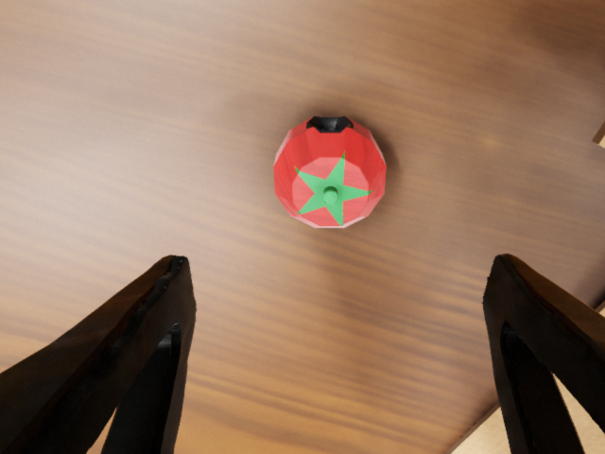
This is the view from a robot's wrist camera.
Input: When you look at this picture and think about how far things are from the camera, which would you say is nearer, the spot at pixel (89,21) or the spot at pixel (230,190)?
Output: the spot at pixel (89,21)
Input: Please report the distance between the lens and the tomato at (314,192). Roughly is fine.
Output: 14 centimeters
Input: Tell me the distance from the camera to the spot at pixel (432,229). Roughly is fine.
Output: 18 centimeters
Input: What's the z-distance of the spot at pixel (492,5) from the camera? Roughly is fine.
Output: 14 centimeters
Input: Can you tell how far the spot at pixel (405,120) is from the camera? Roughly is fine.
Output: 16 centimeters
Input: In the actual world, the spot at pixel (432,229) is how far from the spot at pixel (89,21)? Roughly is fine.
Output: 13 centimeters
